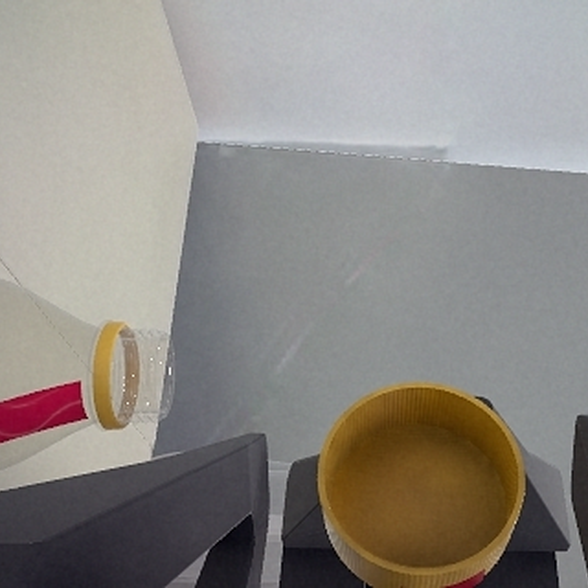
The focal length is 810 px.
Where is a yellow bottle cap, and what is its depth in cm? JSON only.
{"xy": [401, 517], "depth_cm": 12.3}
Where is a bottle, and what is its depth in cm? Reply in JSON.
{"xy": [54, 386], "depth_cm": 21.6}
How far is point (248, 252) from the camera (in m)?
0.962
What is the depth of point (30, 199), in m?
0.496
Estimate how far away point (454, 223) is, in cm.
101.9
